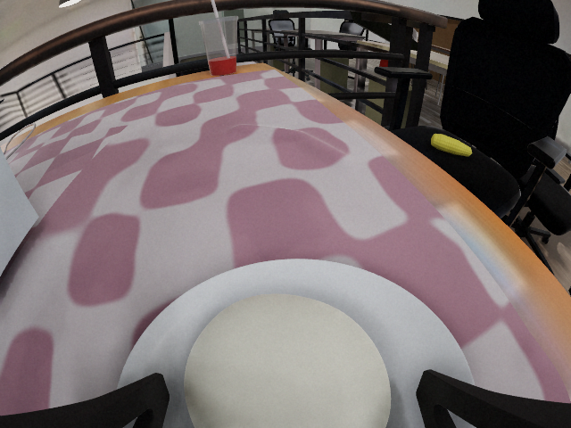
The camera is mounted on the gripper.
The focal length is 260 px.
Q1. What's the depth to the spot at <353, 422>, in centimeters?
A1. I'd say 6.1 centimeters.

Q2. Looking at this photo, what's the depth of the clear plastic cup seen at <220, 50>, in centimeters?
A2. The camera is 52.3 centimeters from the clear plastic cup seen at <220, 50>.

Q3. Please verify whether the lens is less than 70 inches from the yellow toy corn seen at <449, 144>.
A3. Yes

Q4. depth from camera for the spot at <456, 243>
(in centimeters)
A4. It's roughly 15.9 centimeters from the lens.

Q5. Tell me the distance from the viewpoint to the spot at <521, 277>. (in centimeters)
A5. Roughly 13.4 centimeters from the viewpoint.

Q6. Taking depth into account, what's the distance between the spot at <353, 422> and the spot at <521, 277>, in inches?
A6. About 6.8 inches, straight-line.

